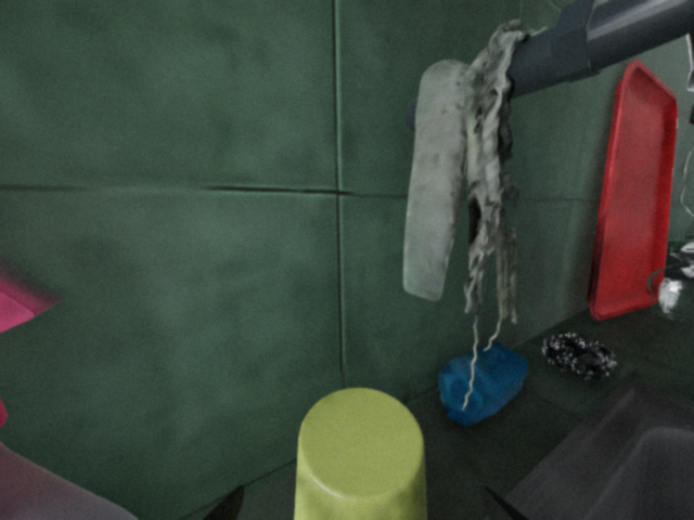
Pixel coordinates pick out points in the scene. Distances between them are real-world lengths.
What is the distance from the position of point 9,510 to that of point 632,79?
74.2 cm

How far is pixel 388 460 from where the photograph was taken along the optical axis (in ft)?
0.378

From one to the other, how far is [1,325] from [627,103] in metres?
0.702

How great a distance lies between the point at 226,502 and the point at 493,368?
10.60 inches

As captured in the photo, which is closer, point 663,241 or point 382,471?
point 382,471

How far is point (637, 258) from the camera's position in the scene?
49.2cm

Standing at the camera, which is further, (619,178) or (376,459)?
(619,178)

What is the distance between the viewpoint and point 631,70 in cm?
35.8

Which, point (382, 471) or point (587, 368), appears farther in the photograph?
point (587, 368)

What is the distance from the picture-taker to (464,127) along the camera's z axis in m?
0.145

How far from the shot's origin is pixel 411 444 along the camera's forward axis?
0.123 meters

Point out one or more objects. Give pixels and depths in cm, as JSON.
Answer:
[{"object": "red tray", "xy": [639, 177], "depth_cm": 46.3}, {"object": "black scourer", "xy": [562, 349], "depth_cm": 30.3}, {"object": "grey rag", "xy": [463, 122], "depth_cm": 14.5}]

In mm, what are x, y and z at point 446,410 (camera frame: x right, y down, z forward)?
(98, 149, 244)

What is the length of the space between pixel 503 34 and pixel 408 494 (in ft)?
0.737

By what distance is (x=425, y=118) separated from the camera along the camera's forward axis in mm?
157

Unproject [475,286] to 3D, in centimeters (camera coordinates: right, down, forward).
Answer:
(8.4, 1.7, 16.1)

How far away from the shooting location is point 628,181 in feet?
1.448

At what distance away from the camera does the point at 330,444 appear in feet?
0.405
